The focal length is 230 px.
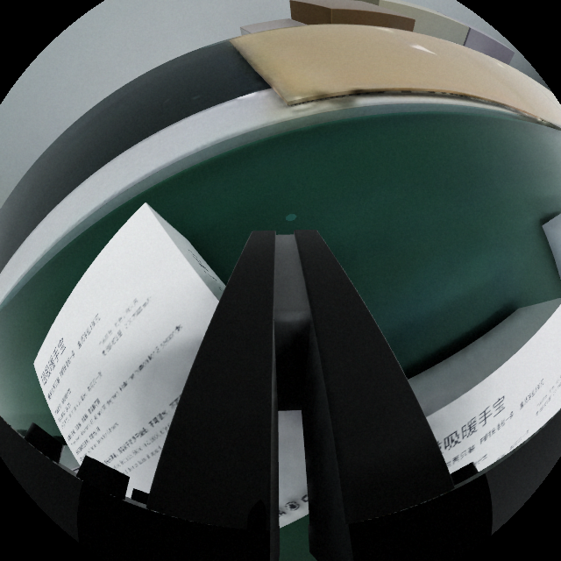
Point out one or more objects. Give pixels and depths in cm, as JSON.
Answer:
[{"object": "brown cardboard sheet", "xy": [371, 60], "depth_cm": 14.4}]

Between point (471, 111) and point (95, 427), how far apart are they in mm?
380

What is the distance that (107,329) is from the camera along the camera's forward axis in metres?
0.069

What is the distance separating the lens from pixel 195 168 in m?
0.137

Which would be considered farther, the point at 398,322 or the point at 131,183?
the point at 131,183

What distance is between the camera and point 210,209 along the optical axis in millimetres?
126

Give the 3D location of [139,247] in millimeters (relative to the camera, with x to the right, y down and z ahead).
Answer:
(-54, -13, 75)

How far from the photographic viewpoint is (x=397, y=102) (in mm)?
127

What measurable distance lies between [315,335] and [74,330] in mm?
107

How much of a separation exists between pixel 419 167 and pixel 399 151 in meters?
0.018

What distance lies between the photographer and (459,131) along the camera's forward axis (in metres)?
0.128

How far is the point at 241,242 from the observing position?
0.389 ft

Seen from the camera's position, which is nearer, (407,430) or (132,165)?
(407,430)

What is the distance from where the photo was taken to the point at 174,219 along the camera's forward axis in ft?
0.419

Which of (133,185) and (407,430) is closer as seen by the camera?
(407,430)

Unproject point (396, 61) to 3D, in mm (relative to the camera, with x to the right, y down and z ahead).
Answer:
(128, -241, 144)

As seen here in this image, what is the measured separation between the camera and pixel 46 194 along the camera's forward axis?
0.581 ft

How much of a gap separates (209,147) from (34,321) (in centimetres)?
23.2
